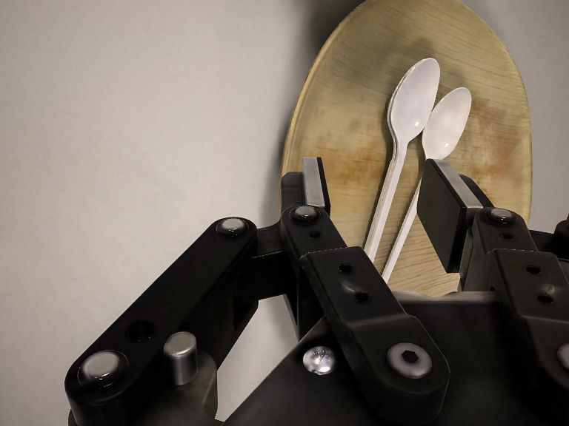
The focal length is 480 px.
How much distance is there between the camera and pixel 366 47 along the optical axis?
11.28 inches

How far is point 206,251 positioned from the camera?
107 millimetres

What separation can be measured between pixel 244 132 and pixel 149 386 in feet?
0.61

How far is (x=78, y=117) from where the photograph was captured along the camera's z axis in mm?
200

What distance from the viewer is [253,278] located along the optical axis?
0.12m

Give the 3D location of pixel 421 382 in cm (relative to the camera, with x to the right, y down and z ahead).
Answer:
(1.9, 2.3, 6.6)

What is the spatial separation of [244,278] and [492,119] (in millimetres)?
313

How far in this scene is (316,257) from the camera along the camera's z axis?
9.7 cm

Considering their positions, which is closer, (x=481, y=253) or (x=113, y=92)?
(x=481, y=253)

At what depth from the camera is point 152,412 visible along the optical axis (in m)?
0.08

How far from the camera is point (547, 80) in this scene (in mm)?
443

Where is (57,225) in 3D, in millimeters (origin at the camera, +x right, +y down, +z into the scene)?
(-95, 5, 200)

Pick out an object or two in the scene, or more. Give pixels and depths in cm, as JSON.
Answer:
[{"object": "white plastic spoon", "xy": [453, 111], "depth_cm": 33.9}]

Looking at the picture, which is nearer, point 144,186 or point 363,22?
point 144,186

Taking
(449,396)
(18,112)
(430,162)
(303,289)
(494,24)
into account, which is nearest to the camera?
(449,396)

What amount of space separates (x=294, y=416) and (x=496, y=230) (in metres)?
0.07

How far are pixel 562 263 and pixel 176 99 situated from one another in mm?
174

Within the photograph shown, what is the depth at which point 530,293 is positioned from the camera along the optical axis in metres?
0.09
